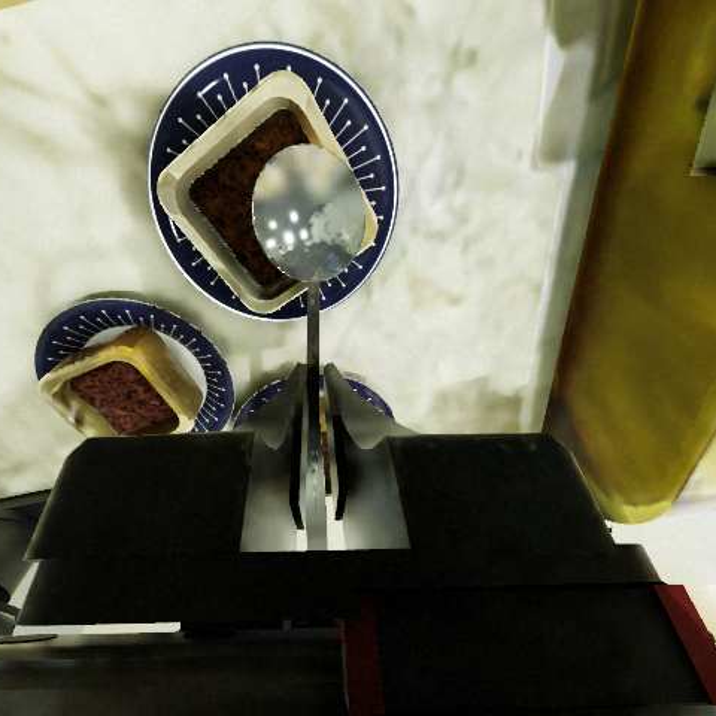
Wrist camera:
Laterally, the small square container at (139, 363) lies away from the gripper tips by 12 cm to the left.
Depth-wise, along the approach, the small square container at (139, 363) lies in front of the fingers by 4 cm.
